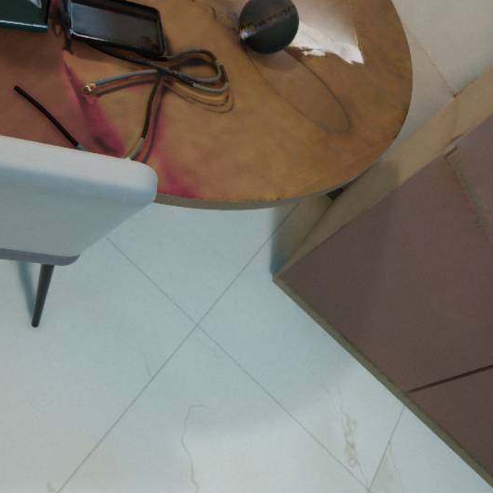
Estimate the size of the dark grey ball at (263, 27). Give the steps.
Real size ≈ 10.0 cm
Edge pixels: (246, 45), (291, 0)
Apparent size = √((291 - 246)² + (45 - 0)²) = 64 px
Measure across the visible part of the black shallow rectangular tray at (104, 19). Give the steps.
Real size ≈ 14.9 cm
Edge pixels: (68, 12), (162, 30)
Apparent size = √((162 - 68)² + (30 - 12)²) = 96 px
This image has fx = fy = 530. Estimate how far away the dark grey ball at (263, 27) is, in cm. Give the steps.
Distance from the camera = focal length × real size / apparent size = 530 × 10.0 / 64 = 82.8 cm
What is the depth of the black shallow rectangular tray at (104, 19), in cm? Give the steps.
Distance from the camera = focal length × real size / apparent size = 530 × 14.9 / 96 = 82.3 cm
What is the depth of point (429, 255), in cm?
124.4
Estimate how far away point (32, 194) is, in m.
0.561
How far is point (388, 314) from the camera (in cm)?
142.5
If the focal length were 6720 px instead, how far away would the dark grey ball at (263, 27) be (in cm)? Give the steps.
Distance from the camera = focal length × real size / apparent size = 6720 × 10.0 / 64 = 1050.0 cm
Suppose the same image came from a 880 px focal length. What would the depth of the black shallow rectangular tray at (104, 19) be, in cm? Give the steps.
Distance from the camera = focal length × real size / apparent size = 880 × 14.9 / 96 = 136.6 cm
